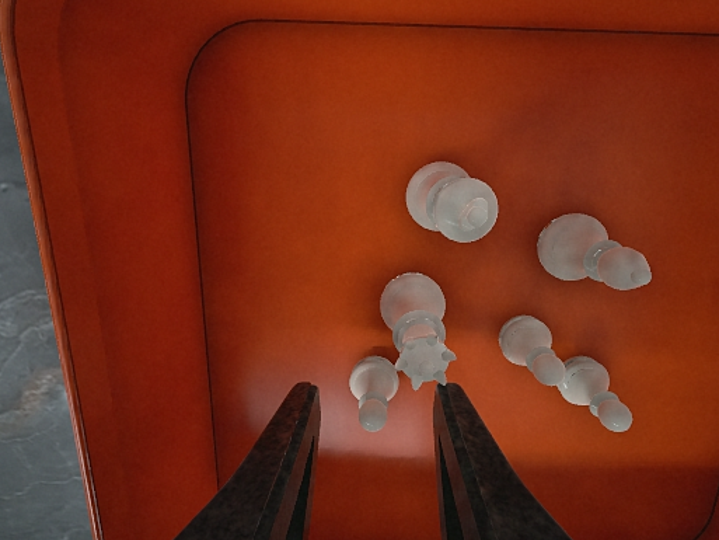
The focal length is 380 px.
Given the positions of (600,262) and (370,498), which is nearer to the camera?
(600,262)

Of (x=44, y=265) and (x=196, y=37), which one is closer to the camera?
(x=44, y=265)

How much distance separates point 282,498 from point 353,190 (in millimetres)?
79

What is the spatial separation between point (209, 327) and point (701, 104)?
163 mm

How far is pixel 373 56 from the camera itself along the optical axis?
0.336 feet

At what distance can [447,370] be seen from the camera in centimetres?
12.7

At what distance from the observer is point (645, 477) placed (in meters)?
0.134

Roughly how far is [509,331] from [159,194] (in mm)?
107

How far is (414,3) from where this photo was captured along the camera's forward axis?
0.086m

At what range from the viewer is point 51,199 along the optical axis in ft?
0.210

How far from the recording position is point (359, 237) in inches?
4.58

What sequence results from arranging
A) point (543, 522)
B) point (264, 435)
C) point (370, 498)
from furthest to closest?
1. point (370, 498)
2. point (264, 435)
3. point (543, 522)

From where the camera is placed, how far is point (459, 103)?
0.104m

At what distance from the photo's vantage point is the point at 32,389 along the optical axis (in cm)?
14.3

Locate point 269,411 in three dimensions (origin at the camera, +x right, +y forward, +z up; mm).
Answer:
(-30, 135, -49)

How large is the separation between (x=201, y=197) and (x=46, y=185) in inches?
2.11

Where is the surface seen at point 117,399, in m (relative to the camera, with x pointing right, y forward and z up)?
(-0.052, 0.086, -0.028)

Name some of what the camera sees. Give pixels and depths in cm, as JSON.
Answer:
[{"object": "white chess pawn", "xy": [582, 379], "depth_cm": 11.5}]
